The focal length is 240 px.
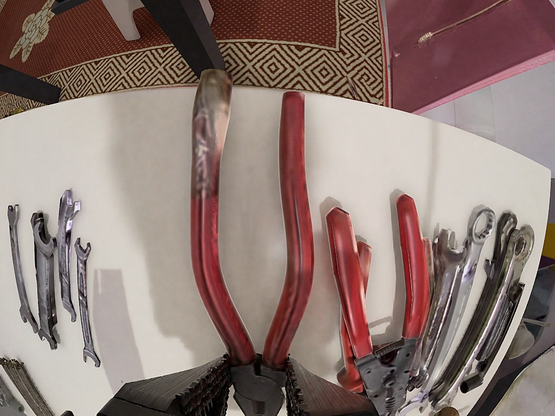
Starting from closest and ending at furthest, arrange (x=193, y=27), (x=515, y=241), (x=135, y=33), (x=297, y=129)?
(x=297, y=129), (x=515, y=241), (x=193, y=27), (x=135, y=33)

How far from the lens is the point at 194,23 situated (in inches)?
8.60

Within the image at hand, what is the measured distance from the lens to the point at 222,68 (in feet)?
1.26

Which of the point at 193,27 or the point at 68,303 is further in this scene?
the point at 193,27

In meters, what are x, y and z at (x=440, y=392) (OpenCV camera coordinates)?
(0.149, 0.169, 0.137)

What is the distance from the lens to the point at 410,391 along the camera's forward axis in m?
0.14

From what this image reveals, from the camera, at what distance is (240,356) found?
102 mm

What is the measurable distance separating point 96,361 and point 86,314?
52 millimetres

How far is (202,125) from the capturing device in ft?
0.27

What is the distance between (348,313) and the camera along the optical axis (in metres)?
0.11

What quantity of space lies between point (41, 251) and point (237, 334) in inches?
6.35

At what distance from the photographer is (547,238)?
17.1 centimetres

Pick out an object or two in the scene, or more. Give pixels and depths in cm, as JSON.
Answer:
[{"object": "shiny spanner", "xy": [432, 335], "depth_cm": 12.5}, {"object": "red wire stripper", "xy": [394, 375], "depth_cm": 11.4}, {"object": "red handled pliers", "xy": [269, 397], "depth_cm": 10.8}, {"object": "silver wrench", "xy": [453, 388], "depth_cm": 13.1}]

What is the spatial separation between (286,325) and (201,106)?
0.319ft

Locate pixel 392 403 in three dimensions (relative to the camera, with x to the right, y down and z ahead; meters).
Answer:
(0.081, 0.138, 0.115)

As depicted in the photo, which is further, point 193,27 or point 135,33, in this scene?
point 135,33

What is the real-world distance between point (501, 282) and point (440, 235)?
0.288ft

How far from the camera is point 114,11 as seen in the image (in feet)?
0.92
